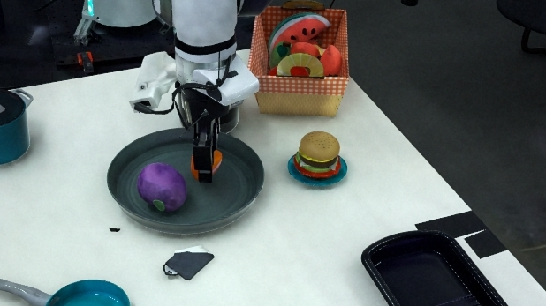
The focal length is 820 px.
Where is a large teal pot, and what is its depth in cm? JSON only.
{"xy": [13, 144], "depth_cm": 134.3}
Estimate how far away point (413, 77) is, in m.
3.091
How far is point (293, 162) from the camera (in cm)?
137.6
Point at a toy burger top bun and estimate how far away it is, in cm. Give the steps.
Position in the image: (318, 150)
Opposite edges: (299, 145), (339, 145)
Span in the image = 339 - 299 = 40 px
True span ≈ 6.6 cm
Distance = focal length · true span / span in the image = 820 · 6.6 / 40 = 135.3 cm
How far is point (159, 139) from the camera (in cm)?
138.5
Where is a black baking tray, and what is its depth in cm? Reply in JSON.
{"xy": [439, 275], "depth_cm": 118.2}
